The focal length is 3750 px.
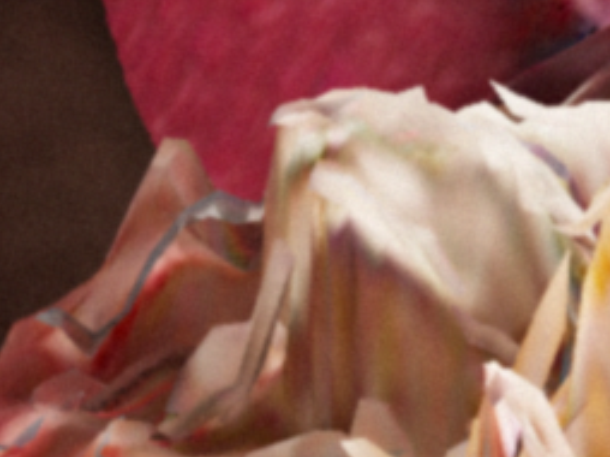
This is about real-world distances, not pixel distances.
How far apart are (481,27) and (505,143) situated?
18.87 inches

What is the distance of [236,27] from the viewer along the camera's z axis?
3.051 ft

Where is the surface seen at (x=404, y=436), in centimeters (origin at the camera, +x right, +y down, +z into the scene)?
(1.2, 2.4, 44.0)

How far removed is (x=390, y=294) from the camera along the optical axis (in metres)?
0.436

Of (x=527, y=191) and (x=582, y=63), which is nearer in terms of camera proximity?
(x=527, y=191)

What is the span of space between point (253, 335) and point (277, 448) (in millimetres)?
21

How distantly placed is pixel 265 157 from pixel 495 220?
50.5cm

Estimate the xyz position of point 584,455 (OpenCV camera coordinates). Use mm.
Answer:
(29, 23, 387)

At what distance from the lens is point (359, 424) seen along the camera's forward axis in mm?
433

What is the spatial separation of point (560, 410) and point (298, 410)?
0.070 metres

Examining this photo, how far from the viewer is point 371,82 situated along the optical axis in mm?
918

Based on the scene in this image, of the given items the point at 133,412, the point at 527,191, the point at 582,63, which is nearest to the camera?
the point at 527,191

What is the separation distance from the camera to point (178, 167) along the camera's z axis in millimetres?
481

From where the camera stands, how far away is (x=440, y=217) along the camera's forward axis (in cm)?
43.6

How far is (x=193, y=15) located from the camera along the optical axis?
94.2 centimetres

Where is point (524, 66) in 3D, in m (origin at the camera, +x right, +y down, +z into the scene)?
(0.054, -0.040, 0.918)

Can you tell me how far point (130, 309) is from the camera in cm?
48.1

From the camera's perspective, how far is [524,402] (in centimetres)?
37.2

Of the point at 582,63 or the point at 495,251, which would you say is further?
the point at 582,63

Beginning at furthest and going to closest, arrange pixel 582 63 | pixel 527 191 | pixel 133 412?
1. pixel 582 63
2. pixel 133 412
3. pixel 527 191

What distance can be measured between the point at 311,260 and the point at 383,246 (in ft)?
0.045
